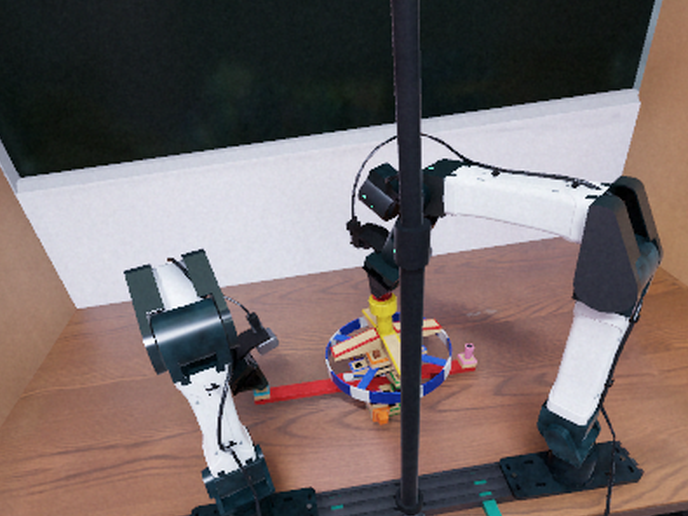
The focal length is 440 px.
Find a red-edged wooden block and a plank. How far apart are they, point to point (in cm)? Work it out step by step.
Red-edged wooden block: at (363, 347), depth ≈ 86.0 cm
Plank: at (296, 393), depth ≈ 89.4 cm
Difference across the image ≈ 16.2 cm
Depth difference = 89.4 - 86.0 = 3.4 cm
Total distance = √(difference across the image² + depth difference²) = √(16.2² + 3.4²) = 16.6 cm
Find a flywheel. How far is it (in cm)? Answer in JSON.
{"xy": [391, 396], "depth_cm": 79.4}
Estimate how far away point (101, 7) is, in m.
0.992
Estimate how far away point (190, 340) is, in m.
0.459
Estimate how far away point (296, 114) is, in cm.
115.4
